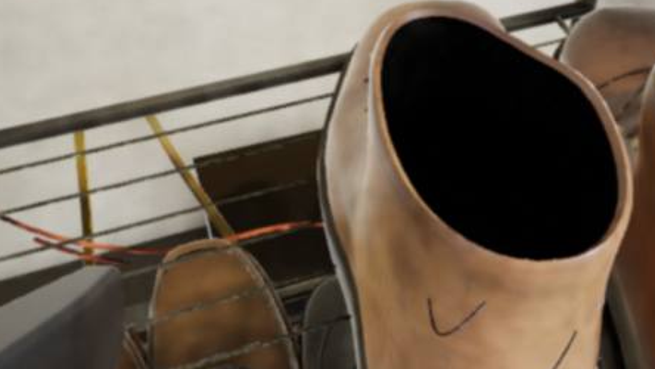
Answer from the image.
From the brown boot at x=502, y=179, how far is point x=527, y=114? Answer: 135 mm
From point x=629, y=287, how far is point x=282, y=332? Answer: 298 mm
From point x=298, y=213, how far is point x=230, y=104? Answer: 131 mm
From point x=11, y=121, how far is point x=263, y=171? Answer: 235 mm
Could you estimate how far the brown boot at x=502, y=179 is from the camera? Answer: 399 mm
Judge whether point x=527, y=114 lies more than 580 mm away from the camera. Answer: nope
